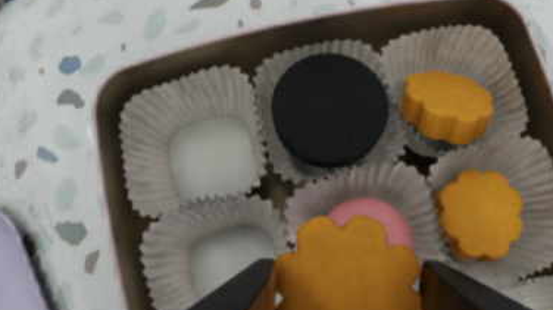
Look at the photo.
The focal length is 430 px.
Operator: Measure the width of the black round cookie at (336, 107) from the image.
Robot: 4.5cm
Operator: Need the closer of the orange scalloped cookie at (324, 298) and the paper cup at (193, 155) to the camera.
Robot: the orange scalloped cookie
